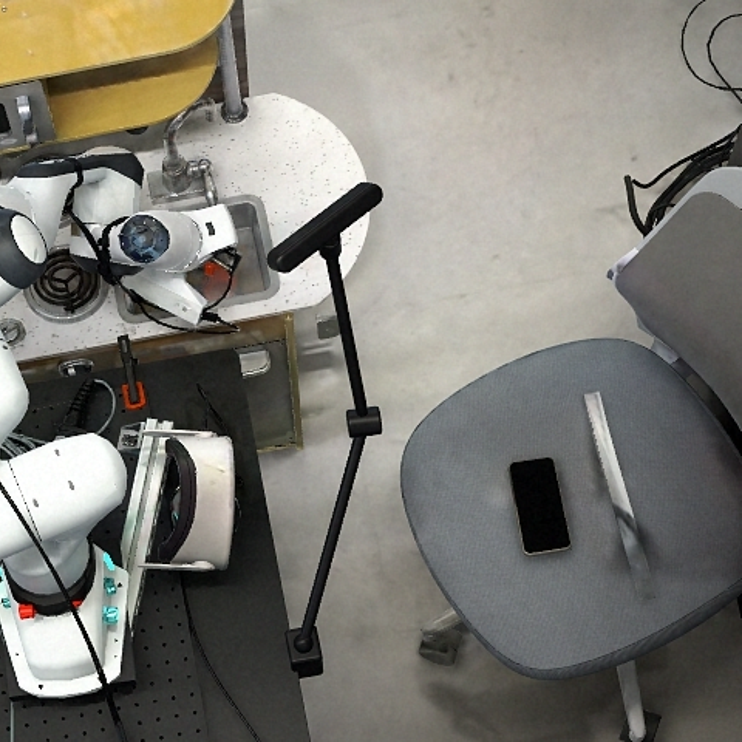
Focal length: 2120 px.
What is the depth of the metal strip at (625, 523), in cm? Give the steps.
Real size ≈ 33.3 cm
Opposite edges: (589, 392), (647, 599)
Size in pixels = √((647 - 589)² + (599 - 392)²) = 215 px
Distance from the camera = focal length × real size / size in pixels = 2120 × 33.3 / 215 = 328.4 cm
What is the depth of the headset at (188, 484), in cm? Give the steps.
Real size ≈ 19.2 cm
Opposite edges: (185, 570), (190, 431)
Size in pixels = √((190 - 185)² + (570 - 431)²) = 139 px
Distance from the camera = focal length × real size / size in pixels = 2120 × 19.2 / 139 = 292.8 cm
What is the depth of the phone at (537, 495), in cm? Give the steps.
Real size ≈ 14.8 cm
Opposite edges: (530, 459), (548, 553)
Size in pixels = √((548 - 530)² + (553 - 459)²) = 96 px
Distance from the camera = focal length × real size / size in pixels = 2120 × 14.8 / 96 = 326.8 cm
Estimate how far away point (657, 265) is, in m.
3.05
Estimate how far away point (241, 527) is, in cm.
295.6
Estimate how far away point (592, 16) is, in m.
4.05
